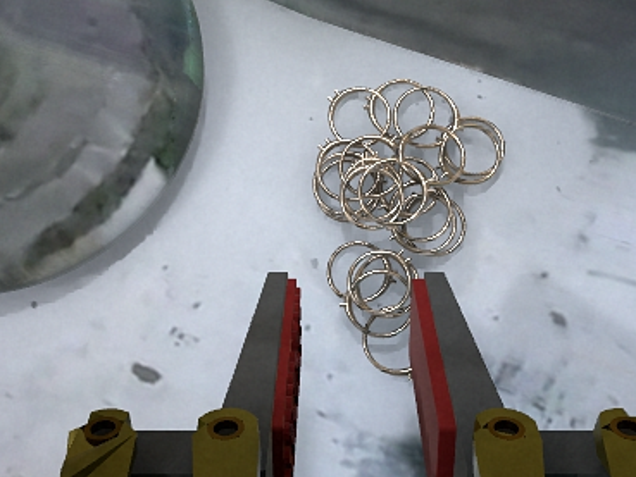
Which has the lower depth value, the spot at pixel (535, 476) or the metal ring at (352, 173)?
The spot at pixel (535, 476) is nearer the lens.

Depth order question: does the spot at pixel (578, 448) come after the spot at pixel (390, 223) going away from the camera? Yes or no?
No

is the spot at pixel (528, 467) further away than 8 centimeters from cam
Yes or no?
Yes

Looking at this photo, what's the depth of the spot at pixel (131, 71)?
It's roughly 23.7 centimeters from the lens.

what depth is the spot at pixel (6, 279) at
I'd estimate 23.2 centimeters.

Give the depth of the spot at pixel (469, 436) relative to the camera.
I'd estimate 14.1 centimeters.

